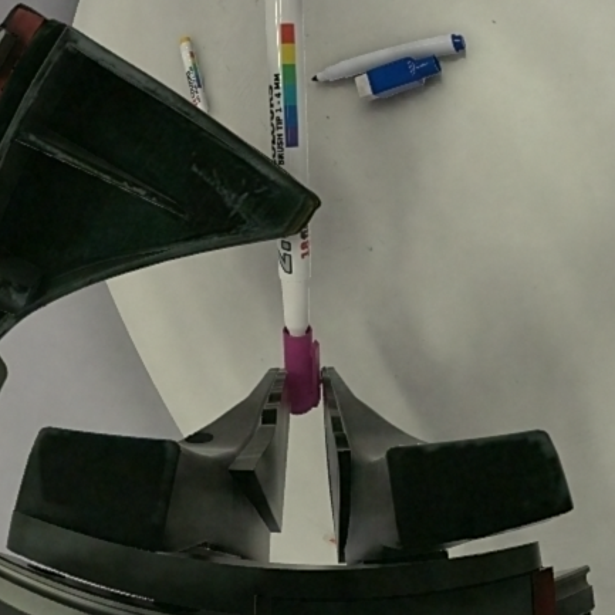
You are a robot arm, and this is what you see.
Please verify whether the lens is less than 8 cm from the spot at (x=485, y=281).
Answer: No
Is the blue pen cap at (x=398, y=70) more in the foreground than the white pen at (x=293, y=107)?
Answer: No
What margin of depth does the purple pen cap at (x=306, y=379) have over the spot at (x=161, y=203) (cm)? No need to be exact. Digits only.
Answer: 6
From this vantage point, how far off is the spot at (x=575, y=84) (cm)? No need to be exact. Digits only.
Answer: 10
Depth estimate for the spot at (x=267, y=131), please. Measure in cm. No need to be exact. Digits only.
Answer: 21
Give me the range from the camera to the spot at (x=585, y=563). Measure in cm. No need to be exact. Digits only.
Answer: 14
